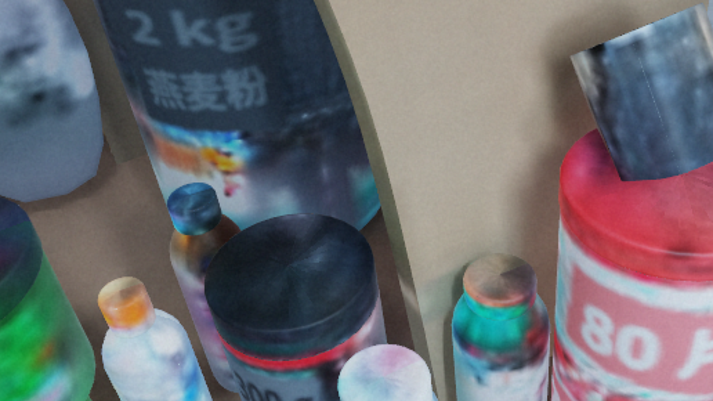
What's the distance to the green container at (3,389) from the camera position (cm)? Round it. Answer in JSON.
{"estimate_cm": 34}
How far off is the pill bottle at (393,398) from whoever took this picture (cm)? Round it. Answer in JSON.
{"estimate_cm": 34}
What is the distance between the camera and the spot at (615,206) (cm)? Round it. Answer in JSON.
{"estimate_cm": 31}
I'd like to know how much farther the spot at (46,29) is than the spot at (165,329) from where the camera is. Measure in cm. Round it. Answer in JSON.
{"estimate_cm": 17}
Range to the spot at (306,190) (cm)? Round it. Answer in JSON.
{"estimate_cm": 53}
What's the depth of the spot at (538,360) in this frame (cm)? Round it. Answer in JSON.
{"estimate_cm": 38}
